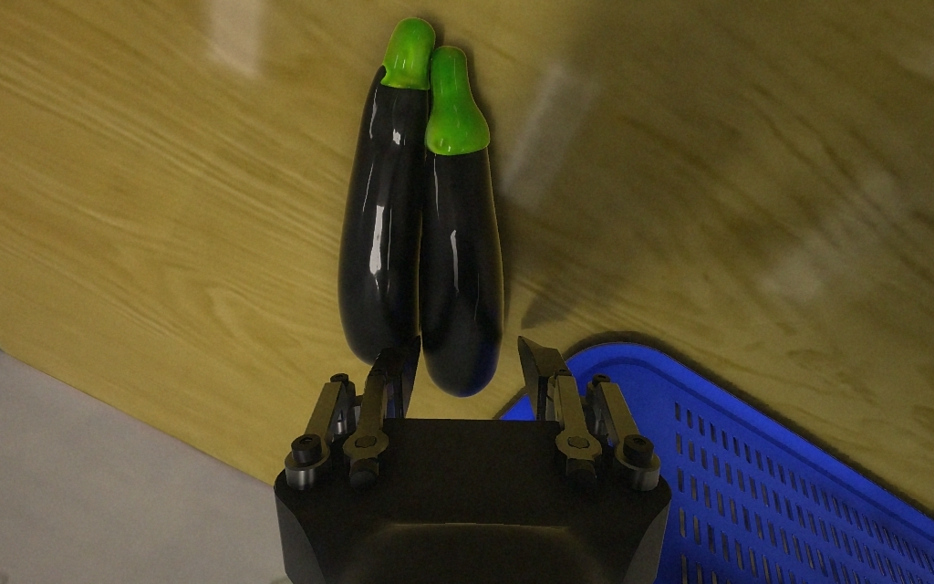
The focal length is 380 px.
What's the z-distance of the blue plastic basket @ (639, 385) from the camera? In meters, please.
Looks like 0.192 meters.
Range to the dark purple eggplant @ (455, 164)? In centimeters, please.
About 15.1 centimeters.
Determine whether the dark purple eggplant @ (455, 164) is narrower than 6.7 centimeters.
yes
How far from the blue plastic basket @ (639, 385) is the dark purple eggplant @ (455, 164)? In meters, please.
Around 0.141 meters, point to point.
